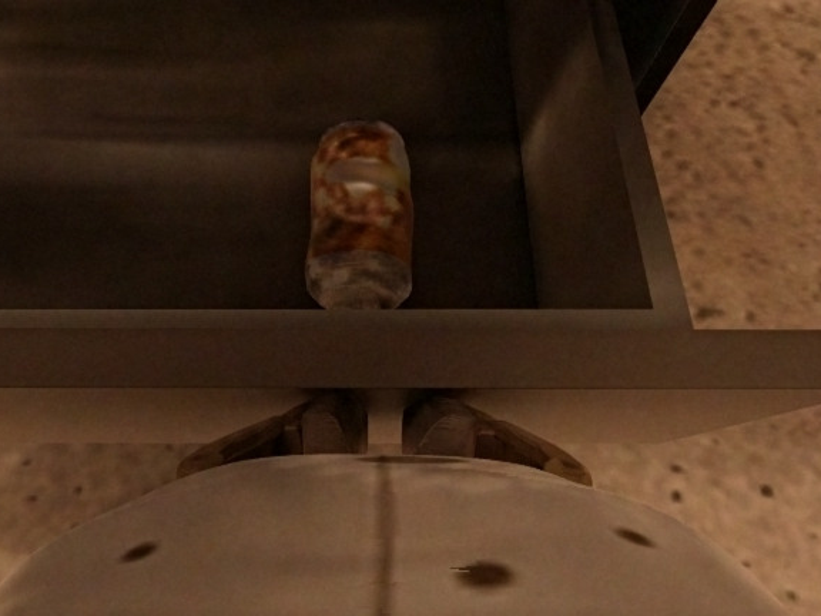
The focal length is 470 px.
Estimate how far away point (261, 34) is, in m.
0.398
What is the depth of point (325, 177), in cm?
27.4
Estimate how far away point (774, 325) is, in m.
0.463
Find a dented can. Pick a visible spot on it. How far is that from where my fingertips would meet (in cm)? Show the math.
Where the fingertips would meet: at (384, 430), depth ≈ 17.8 cm
Dented can: at (361, 240), depth ≈ 25.4 cm
Ahead = object depth − fingertip depth = 25.4 − 17.8 = 7.6 cm
Right of the fingertips ≈ -1.2 cm
Down from the fingertips ≈ -8.2 cm
Distance = √(ahead² + right² + down²) = √(7.6² + (-1.2)² + (-8.2)²) = 11.2 cm
